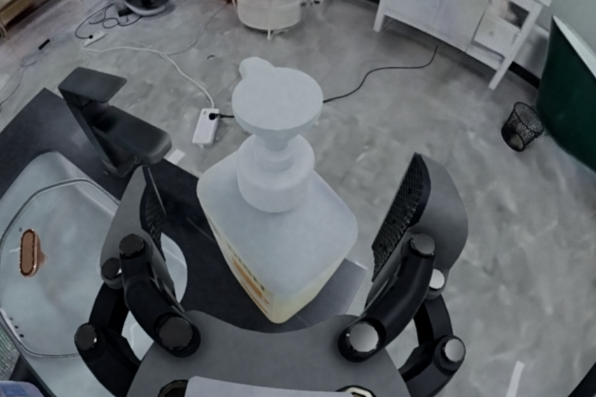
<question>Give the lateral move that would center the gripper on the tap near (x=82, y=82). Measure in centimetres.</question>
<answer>left by 23.5 cm</answer>
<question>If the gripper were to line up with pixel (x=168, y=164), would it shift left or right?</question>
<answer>left</answer>
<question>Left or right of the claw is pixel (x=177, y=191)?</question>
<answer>left</answer>
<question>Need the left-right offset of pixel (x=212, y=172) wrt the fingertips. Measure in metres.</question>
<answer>left by 0.040 m</answer>
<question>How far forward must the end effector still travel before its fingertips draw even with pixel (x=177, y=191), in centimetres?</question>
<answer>around 17.8 cm</answer>
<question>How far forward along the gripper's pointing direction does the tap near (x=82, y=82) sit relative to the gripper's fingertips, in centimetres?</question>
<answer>around 19.2 cm</answer>
